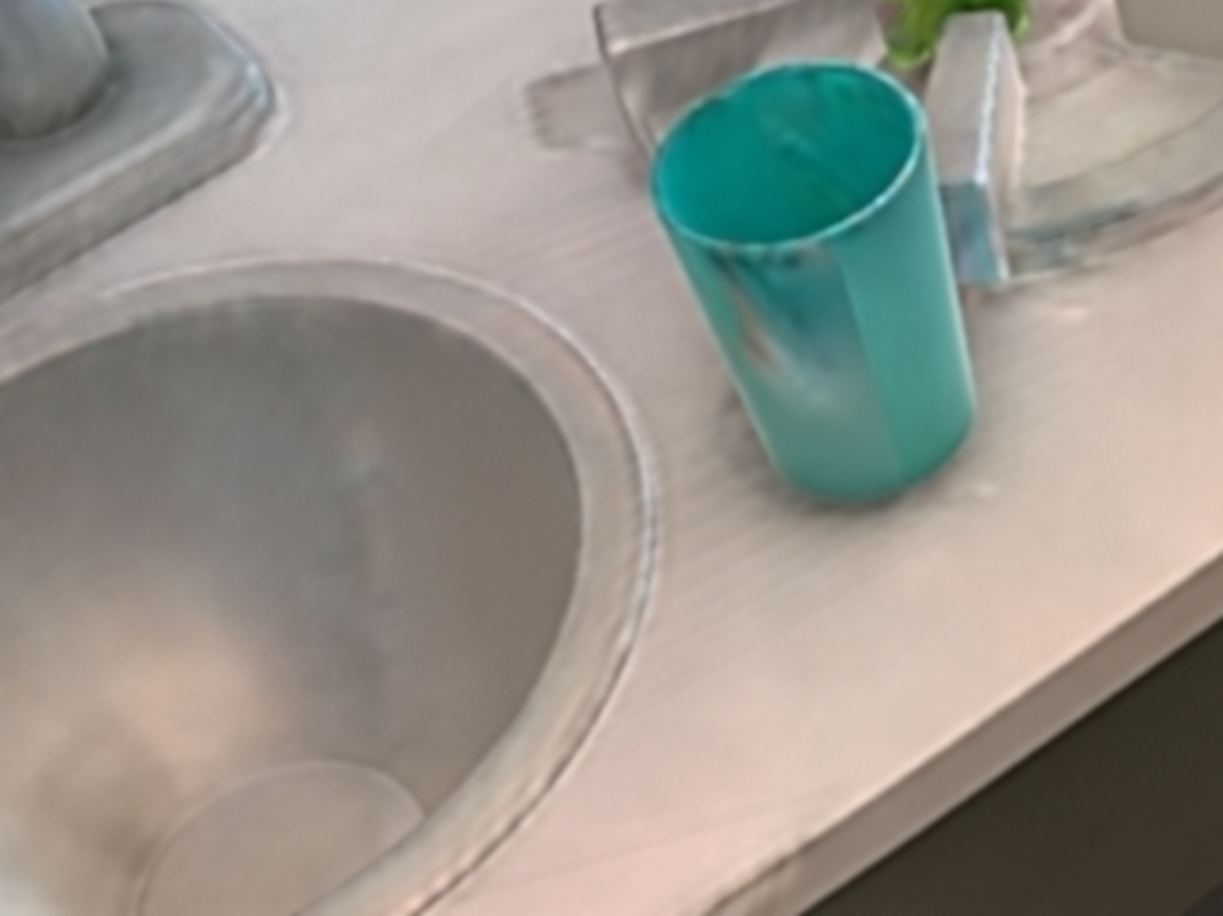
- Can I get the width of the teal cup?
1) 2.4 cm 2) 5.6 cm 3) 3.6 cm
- 3)
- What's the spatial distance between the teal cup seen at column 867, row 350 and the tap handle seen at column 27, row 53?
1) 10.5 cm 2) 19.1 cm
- 2)
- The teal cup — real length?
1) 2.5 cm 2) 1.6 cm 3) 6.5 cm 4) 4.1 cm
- 3)
